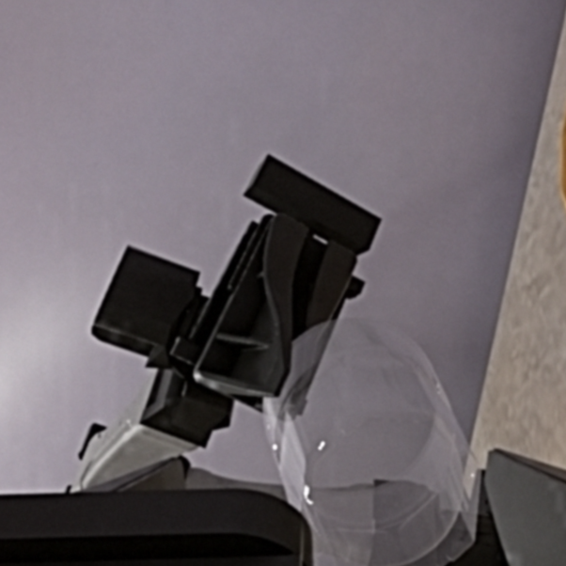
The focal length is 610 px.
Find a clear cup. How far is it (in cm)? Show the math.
Position in the image: (385, 400)
Endpoints: (287, 497), (454, 417)
Size in the image = √((454 − 287)² + (497 − 417)²) = 185 px
True size ≈ 6.5 cm
Depth = focal length × true size / size in the image = 610 × 6.5 / 185 = 21.4 cm
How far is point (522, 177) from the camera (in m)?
0.847
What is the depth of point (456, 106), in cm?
83.1
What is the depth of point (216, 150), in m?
0.827
